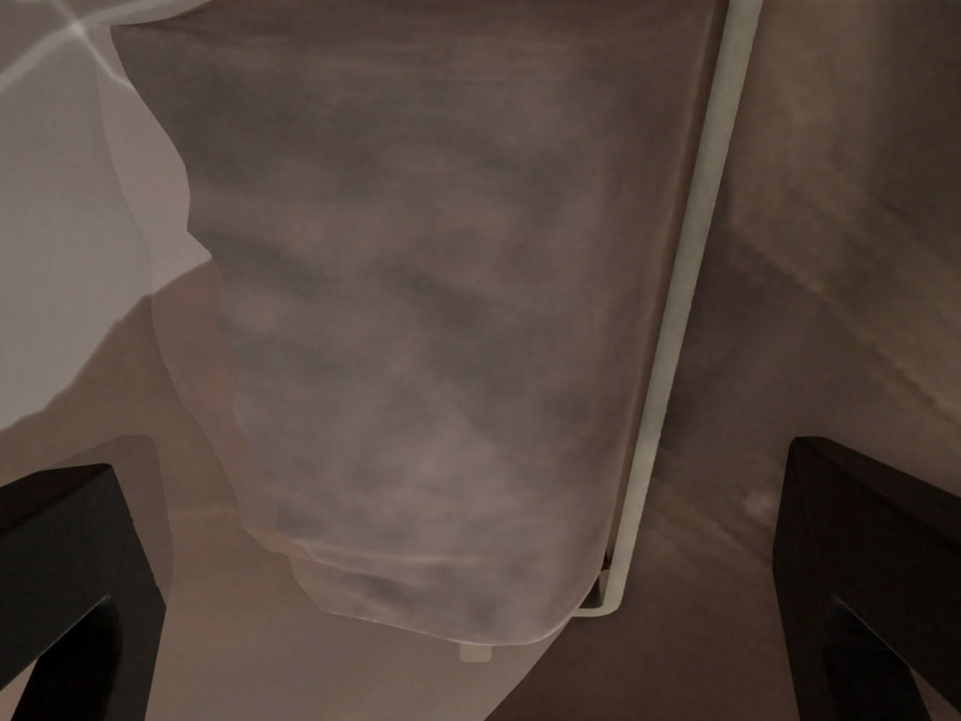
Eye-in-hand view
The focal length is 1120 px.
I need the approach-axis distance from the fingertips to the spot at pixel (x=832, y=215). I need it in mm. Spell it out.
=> Nine millimetres.
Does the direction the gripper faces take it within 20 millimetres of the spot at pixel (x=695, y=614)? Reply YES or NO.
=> NO.
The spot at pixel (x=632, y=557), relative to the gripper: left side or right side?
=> Right.
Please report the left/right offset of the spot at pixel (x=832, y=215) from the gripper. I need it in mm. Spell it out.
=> Right: thirty millimetres.
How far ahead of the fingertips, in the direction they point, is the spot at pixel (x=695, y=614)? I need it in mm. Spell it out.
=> Twenty-one millimetres.
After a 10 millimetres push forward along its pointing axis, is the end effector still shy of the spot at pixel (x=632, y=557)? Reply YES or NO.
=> YES.
